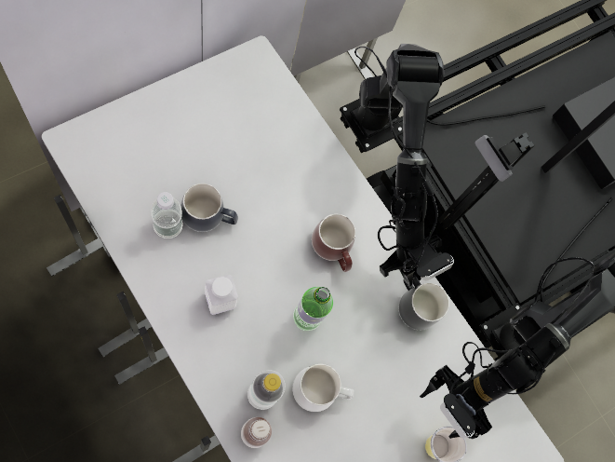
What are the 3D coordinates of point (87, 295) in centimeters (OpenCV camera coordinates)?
(-66.9, 19.8, 243.2)

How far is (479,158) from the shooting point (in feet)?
6.322

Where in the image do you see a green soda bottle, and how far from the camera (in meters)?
(314, 298), 1.468 meters

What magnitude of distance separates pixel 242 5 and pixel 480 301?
111.1cm

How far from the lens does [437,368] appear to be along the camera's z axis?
169.2 cm

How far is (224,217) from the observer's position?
1.706m

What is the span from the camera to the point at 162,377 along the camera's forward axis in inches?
94.01

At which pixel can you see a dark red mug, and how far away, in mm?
(332,231), 1747 mm

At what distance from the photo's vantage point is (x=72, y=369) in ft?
7.749

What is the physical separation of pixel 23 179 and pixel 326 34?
41.31 inches

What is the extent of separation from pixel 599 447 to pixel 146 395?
145.7cm

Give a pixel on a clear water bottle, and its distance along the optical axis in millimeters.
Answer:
[166, 224], 1593 millimeters

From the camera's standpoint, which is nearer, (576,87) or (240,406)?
(240,406)

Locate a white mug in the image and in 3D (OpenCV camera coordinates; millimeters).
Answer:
(307,388), at (0, 330, 1637)

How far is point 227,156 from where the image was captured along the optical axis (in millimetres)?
1773

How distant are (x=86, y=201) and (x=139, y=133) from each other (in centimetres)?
19.1

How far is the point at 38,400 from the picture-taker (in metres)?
2.324

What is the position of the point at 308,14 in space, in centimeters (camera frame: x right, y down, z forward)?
(0.3, -58.9, 214.0)

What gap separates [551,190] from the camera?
1.928m

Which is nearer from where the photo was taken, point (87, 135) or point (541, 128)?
point (87, 135)

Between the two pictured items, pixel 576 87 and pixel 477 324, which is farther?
pixel 477 324

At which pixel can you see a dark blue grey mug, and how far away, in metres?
(208,208), 1.725 metres
